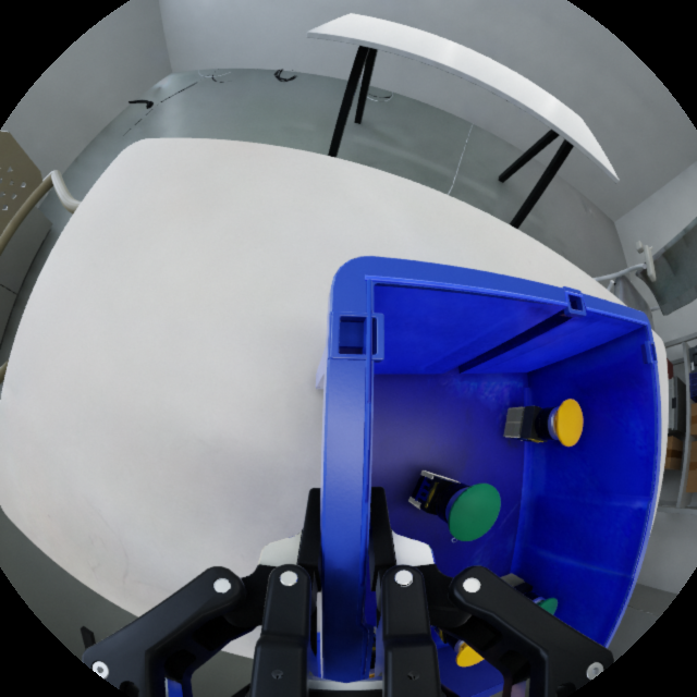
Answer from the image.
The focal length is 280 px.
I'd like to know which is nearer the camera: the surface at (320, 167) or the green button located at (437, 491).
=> green button located at (437, 491)
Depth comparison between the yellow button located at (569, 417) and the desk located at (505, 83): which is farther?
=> desk
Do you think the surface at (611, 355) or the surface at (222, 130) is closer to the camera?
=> surface at (611, 355)
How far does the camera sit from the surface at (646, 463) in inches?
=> 4
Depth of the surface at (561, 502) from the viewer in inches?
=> 7
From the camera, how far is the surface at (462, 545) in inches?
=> 8
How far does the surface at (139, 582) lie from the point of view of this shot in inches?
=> 6
